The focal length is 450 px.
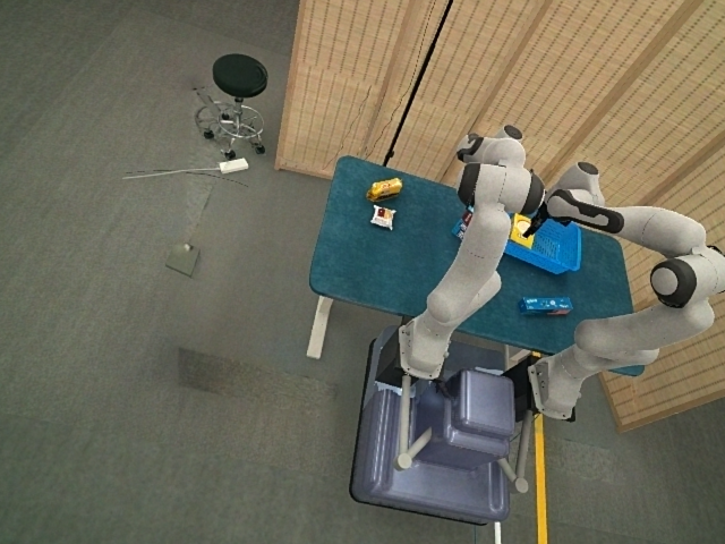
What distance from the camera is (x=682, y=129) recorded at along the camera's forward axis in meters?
2.09

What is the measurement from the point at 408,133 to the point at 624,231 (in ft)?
5.13

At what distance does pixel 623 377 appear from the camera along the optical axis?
2.51 meters

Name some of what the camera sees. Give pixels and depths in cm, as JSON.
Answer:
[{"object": "stool", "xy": [249, 76], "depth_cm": 249.0}, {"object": "yellow snack pack", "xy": [393, 190], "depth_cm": 188.1}, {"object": "long blue box", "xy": [554, 304], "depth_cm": 179.5}, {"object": "lamp stand", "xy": [423, 69], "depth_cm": 194.2}]

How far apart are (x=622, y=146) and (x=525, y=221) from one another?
2.572 feet

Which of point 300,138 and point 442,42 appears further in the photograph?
point 300,138

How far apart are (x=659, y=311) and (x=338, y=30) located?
1784 millimetres

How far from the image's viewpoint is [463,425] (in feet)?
4.84

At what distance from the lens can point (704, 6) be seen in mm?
1738

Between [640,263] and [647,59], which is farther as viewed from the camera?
[640,263]

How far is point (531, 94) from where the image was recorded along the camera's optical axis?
7.254 feet

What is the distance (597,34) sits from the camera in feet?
6.31

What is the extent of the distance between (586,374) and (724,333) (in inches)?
40.99

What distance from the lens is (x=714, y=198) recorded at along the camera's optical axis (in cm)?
208.1

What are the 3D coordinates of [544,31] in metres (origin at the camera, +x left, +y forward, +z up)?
(-0.799, 1.975, 1.058)

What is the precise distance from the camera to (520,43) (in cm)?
204.1

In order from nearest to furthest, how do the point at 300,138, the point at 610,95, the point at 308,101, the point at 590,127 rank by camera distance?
the point at 610,95 → the point at 590,127 → the point at 308,101 → the point at 300,138

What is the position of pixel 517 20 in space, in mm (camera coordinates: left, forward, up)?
(-677, 1968, 1098)
